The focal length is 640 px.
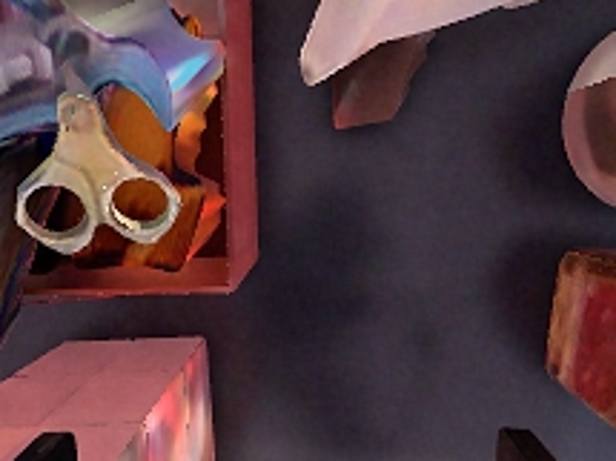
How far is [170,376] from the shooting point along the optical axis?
26.8cm

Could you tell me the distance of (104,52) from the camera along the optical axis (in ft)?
0.663

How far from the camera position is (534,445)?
11.4 centimetres

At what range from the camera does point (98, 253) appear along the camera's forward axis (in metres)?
0.250

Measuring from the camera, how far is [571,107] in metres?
0.324

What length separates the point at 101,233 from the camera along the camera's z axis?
251 millimetres

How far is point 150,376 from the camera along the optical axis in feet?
0.883
